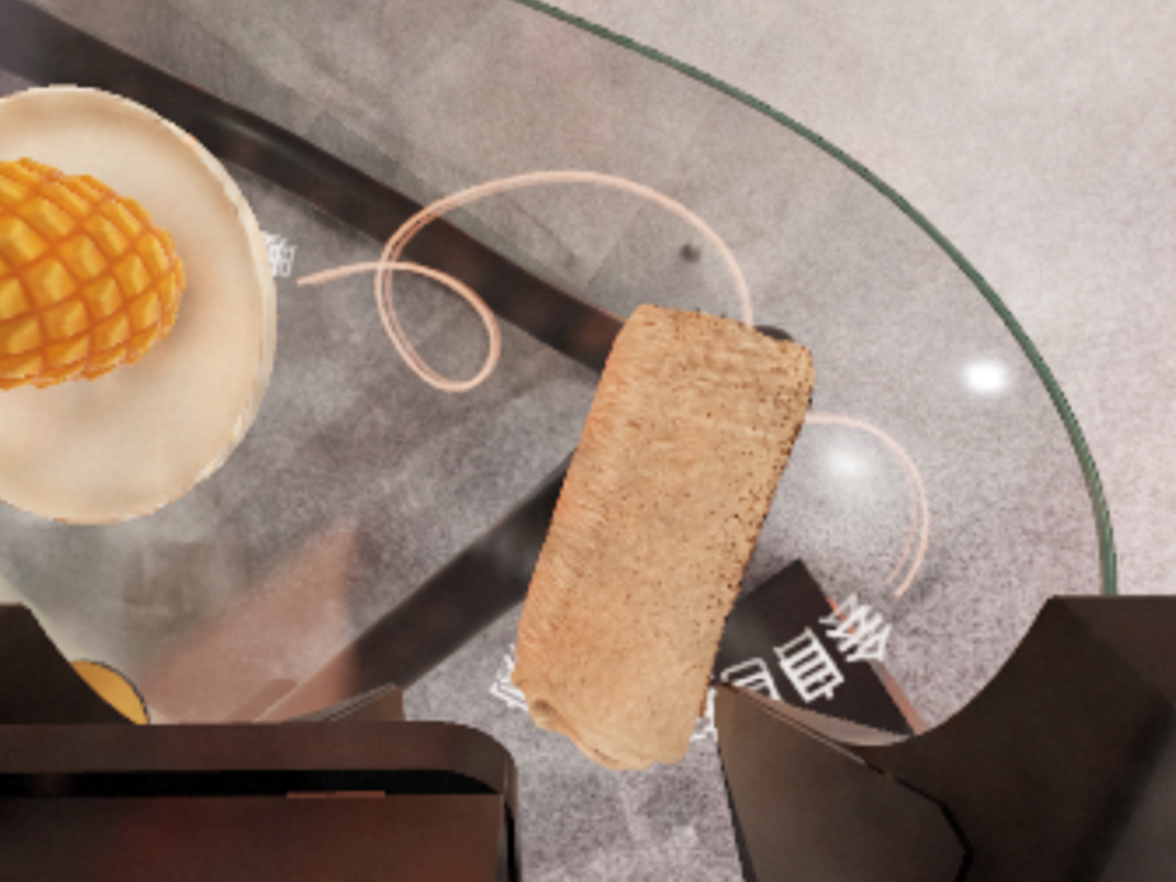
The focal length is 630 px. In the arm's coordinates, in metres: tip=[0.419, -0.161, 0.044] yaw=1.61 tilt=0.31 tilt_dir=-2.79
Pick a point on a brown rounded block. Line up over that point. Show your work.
Brown rounded block: at (586, 617)
Spot straight below the gripper: (586, 540)
Error right in the picture: about 0.001 m
Error up in the picture: about -0.026 m
Picture right, in the arm's axes = (cos(yaw), sin(yaw)) = (cos(1.61), sin(1.61)) = (-0.039, 0.999)
Picture up, in the arm's axes = (-sin(yaw), cos(yaw)) = (-0.999, -0.039)
Move = error right * picture right + error up * picture up = 0.001 * (-0.039, 0.999) + (-0.026) * (-0.999, -0.039) = (0.026, 0.002) m
New position = tip + move = (0.419, -0.161) + (0.026, 0.002) = (0.445, -0.159) m
Length of the move = sqrt(0.026^2 + 0.002^2) = 0.026 m
Lined up to begin with (within 0.02 m)? 0.026 >= 0.02, so no
